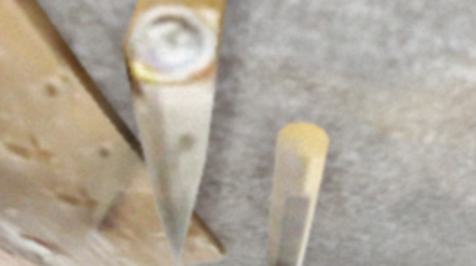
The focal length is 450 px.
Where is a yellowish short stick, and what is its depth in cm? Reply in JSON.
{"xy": [285, 252], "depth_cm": 14.1}
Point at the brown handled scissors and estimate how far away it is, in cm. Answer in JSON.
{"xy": [183, 37], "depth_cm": 9.5}
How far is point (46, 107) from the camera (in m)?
0.11
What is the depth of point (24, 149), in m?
0.12
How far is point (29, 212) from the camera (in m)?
0.14
